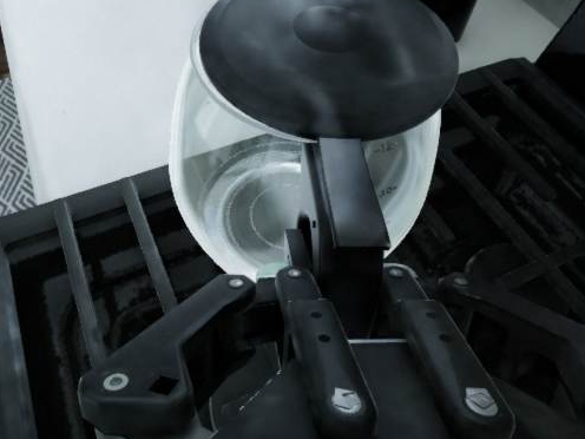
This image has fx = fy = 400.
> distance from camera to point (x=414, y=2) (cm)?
approx. 19.5 centimeters
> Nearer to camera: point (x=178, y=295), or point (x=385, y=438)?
point (x=385, y=438)
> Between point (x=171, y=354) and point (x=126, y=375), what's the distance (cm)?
approx. 1.1 centimeters
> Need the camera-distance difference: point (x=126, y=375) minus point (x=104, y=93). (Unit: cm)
approx. -33.1 centimeters
